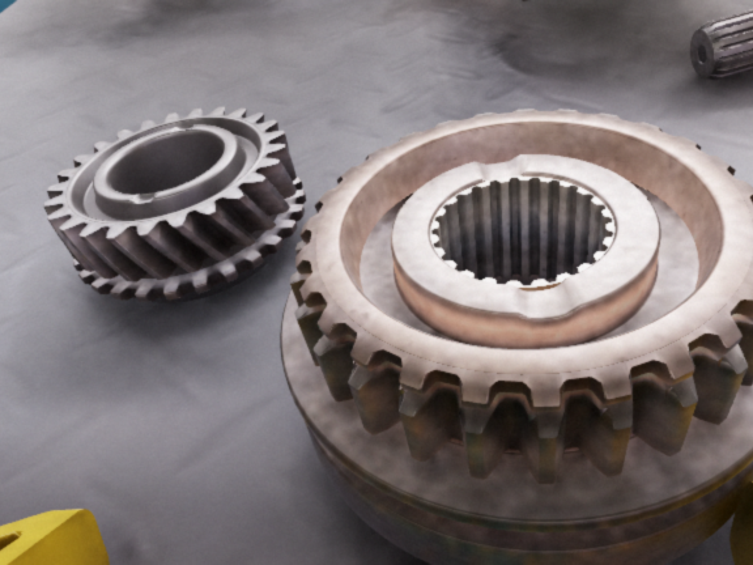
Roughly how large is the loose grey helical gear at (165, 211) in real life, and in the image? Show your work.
Physical span ≈ 6.3 cm
Edge pixels: (65, 246), (294, 168)
Apparent span = √((294 - 65)² + (246 - 168)²) = 242 px
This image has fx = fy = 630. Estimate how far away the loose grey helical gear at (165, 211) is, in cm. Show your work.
Distance = focal length × physical span / apparent span = 630 × 6.3 / 242 = 16.4 cm
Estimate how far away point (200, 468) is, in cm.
13.1
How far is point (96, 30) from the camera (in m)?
0.376
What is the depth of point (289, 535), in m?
0.117
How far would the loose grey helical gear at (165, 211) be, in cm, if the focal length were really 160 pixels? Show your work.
Distance = focal length × physical span / apparent span = 160 × 6.3 / 242 = 4.2 cm
